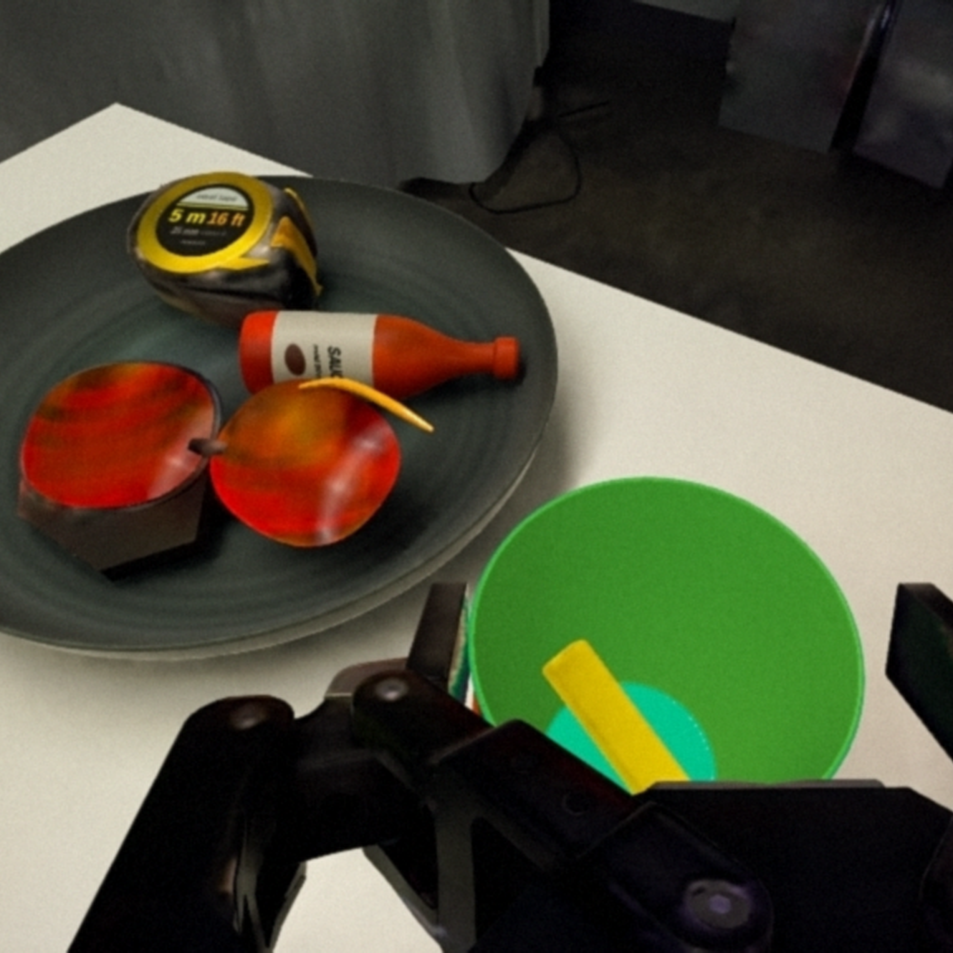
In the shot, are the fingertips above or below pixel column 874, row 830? above
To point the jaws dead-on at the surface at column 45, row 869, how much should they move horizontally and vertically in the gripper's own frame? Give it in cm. left by 17.0, down by 9.7
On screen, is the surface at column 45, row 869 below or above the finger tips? below
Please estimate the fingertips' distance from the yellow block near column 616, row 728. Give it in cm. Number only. 4.6
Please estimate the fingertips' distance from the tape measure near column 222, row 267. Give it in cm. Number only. 25.0
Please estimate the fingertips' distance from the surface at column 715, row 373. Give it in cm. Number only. 21.3
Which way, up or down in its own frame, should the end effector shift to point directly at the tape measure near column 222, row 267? up
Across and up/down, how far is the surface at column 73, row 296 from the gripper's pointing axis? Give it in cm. left by 23.5, up by 4.8
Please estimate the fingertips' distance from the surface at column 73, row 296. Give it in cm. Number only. 32.3
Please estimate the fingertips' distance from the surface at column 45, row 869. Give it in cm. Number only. 19.9
